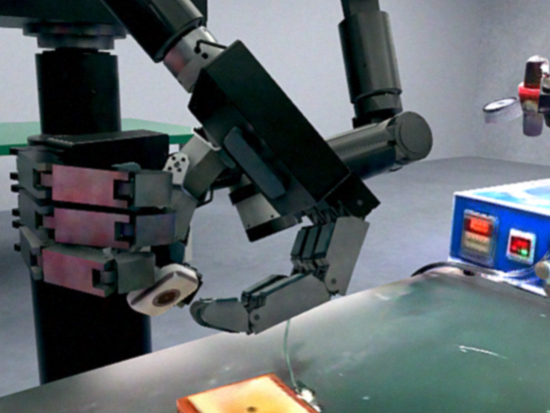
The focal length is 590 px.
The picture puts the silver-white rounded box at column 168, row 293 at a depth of 0.471m.
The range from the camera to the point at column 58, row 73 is 0.713m.
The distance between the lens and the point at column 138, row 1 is 0.418m.
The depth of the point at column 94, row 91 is 0.728m.
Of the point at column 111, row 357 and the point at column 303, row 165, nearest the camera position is the point at column 303, row 165.
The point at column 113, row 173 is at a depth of 0.430m.
